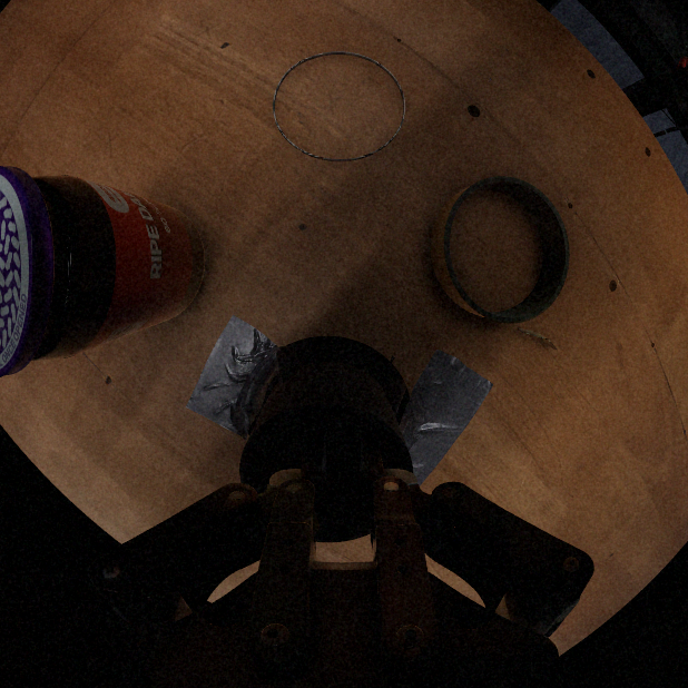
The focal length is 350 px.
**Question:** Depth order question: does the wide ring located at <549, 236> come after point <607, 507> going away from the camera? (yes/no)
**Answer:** No.

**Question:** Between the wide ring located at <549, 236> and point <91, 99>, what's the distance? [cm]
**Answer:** About 33 cm.

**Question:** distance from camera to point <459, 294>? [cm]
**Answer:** About 17 cm.

